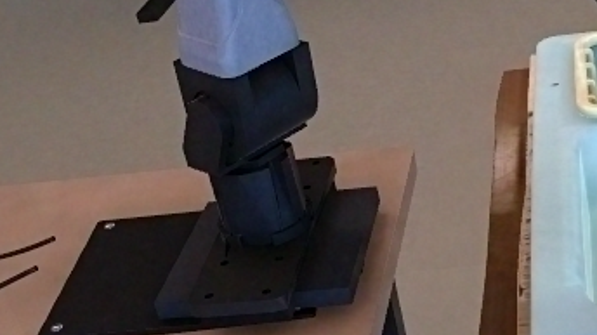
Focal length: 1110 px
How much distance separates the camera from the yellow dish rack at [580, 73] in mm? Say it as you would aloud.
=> seven hundred forty-nine millimetres
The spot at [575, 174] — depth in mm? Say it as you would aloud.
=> six hundred forty-seven millimetres
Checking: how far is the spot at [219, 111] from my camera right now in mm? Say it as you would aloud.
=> seven hundred twenty-seven millimetres
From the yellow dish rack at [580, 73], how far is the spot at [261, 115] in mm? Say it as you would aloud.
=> two hundred twenty-one millimetres
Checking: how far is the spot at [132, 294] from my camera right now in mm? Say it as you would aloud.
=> eight hundred thirty-one millimetres
